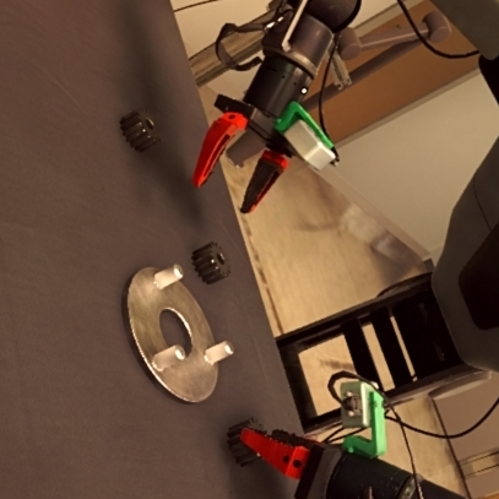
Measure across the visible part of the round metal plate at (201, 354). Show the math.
Real size ≈ 13.8 cm
Edge pixels: (132, 274), (211, 393)
Apparent size = sqrt((211 - 132)^2 + (393 - 274)^2) = 143 px
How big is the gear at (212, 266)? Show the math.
Real size ≈ 4.2 cm
Edge pixels: (202, 246), (219, 280)
Apparent size = sqrt((219 - 202)^2 + (280 - 246)^2) = 38 px
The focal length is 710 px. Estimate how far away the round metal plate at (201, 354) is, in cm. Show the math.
Depth = focal length * real size / apparent size = 710 * 13.8 / 143 = 68.5 cm
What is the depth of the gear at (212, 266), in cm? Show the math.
Depth = focal length * real size / apparent size = 710 * 4.2 / 38 = 78.5 cm
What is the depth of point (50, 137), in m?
0.645
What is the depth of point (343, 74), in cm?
148.2
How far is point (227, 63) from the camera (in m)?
0.745
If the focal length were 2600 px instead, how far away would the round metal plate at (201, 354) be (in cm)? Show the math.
Depth = focal length * real size / apparent size = 2600 * 13.8 / 143 = 250.9 cm
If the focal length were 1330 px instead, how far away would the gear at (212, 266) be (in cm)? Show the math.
Depth = focal length * real size / apparent size = 1330 * 4.2 / 38 = 147.0 cm
